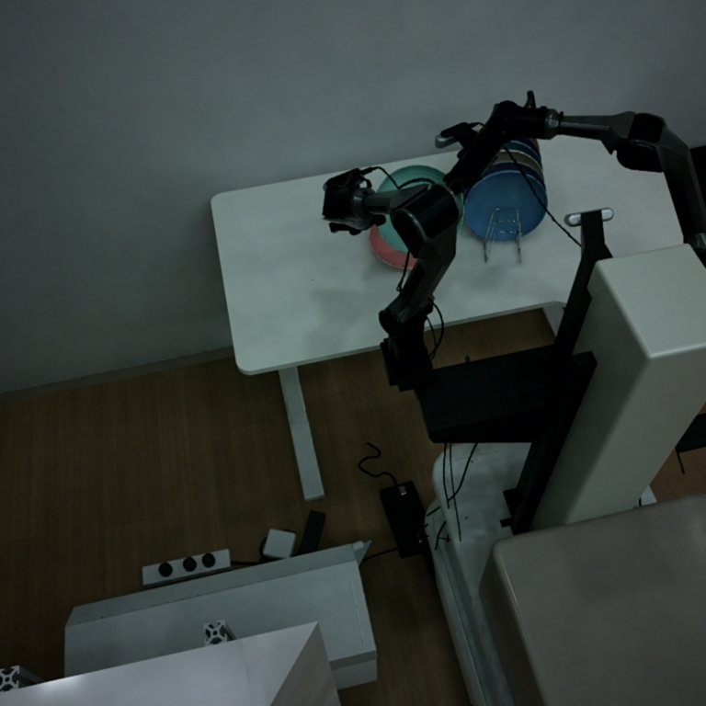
measured depth of the spot at pixel (73, 387) - 2.56 m
measured depth of the spot at pixel (581, 312) - 1.19 m
measured depth of the spot at pixel (701, 549) - 1.45 m
measured depth of the spot at pixel (150, 661) - 1.00 m
measured depth of the spot at pixel (515, 51) - 1.87 m
measured depth of the spot at pixel (287, 365) - 1.69 m
